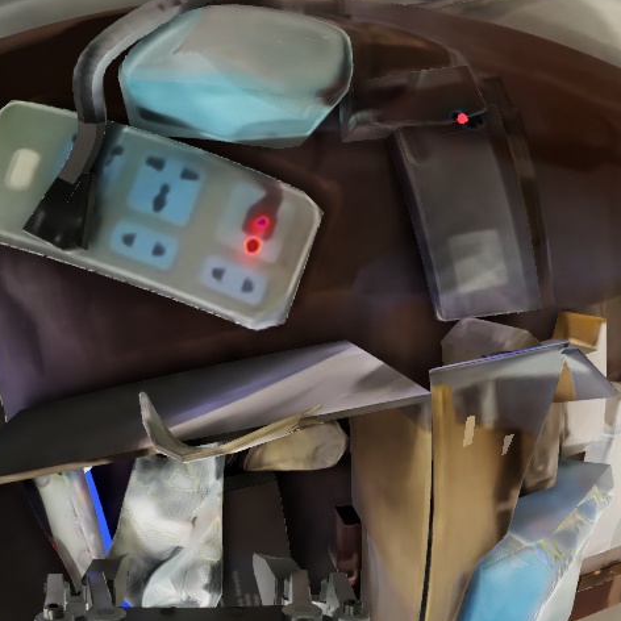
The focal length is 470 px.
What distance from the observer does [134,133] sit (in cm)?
22.5

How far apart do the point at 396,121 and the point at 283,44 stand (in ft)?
0.27

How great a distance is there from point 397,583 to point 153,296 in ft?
0.68

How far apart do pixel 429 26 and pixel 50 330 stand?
33.3 centimetres

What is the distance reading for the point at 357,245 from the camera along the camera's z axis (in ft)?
0.96

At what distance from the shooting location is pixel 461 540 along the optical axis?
19.7cm

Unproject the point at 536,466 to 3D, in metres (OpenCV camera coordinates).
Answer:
(0.133, 0.077, 0.241)

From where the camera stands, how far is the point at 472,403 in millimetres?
182

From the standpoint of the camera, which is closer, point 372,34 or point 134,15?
point 134,15

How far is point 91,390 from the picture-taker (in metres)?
0.26

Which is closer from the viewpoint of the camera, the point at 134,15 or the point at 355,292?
the point at 134,15

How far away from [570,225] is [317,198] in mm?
201

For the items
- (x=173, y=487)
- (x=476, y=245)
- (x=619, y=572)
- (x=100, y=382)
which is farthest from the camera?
(x=619, y=572)

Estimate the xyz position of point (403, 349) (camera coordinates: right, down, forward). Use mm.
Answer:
(60, 23, 303)

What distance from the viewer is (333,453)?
0.28 metres

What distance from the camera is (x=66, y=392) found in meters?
0.26

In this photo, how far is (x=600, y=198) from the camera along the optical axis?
339 mm
